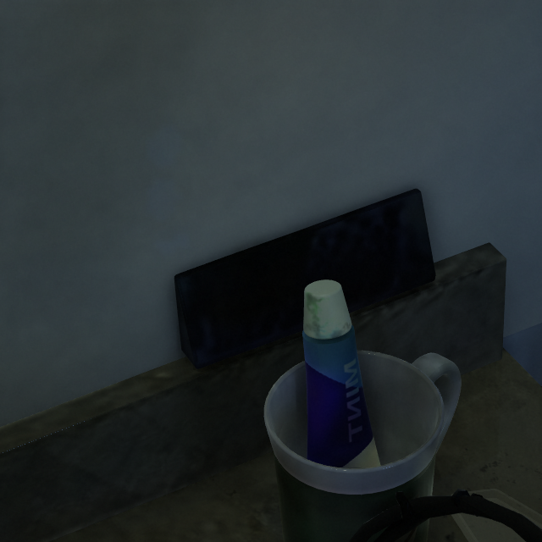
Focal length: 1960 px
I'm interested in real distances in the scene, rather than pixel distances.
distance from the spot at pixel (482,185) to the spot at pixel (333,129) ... 12 centimeters
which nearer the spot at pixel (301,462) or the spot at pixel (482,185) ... the spot at pixel (301,462)
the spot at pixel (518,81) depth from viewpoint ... 108 centimeters
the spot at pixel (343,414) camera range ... 101 centimeters
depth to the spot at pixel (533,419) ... 114 centimeters
